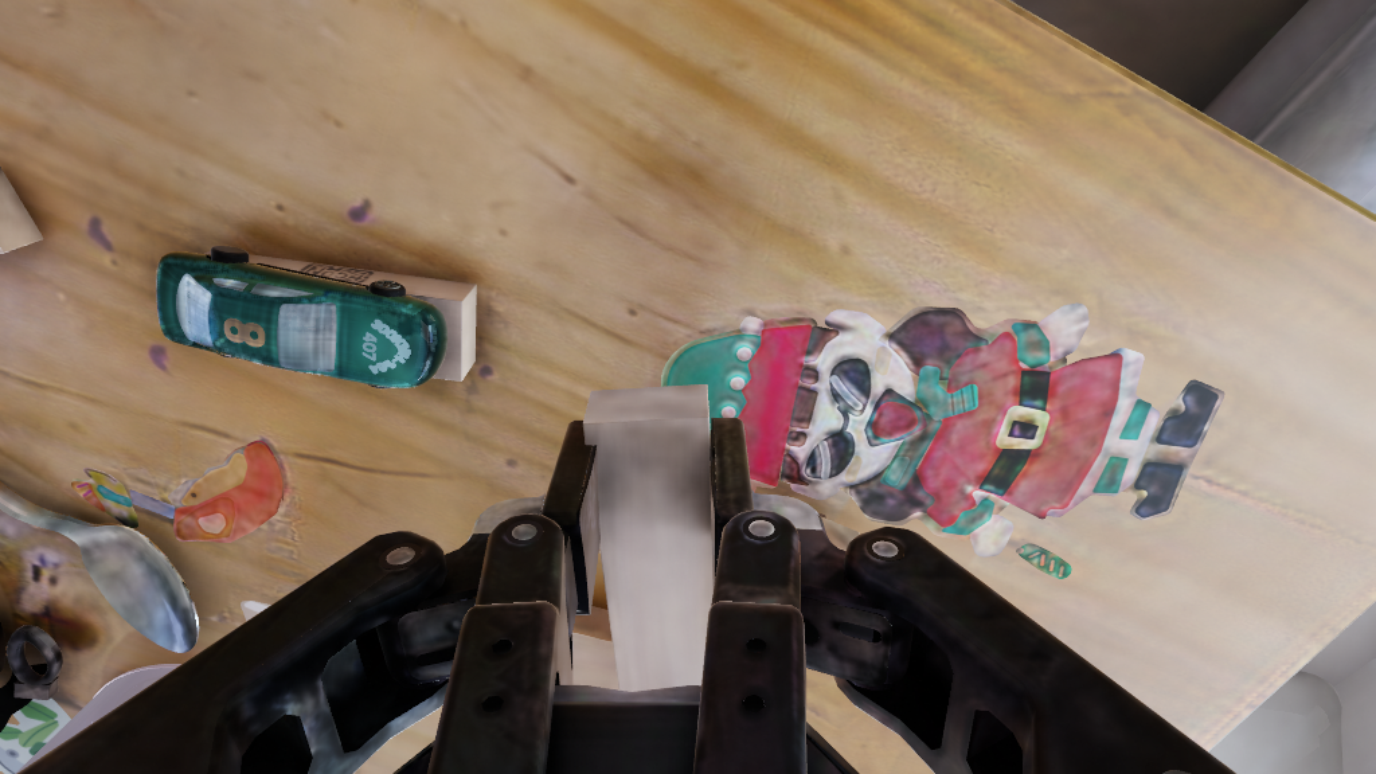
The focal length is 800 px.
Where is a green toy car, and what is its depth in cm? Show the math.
Position in the image: (274, 300)
Edge pixels: (155, 286), (447, 349)
Apparent size = √((447 - 155)² + (349 - 286)²) = 299 px
Actual size ≈ 7.4 cm
Distance = focal length · actual size / apparent size = 800 · 7.4 / 299 = 19.8 cm
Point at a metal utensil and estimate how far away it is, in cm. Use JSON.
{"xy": [125, 551], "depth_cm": 27.4}
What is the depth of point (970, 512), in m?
0.260
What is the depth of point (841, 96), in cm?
20.6
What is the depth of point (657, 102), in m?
0.208
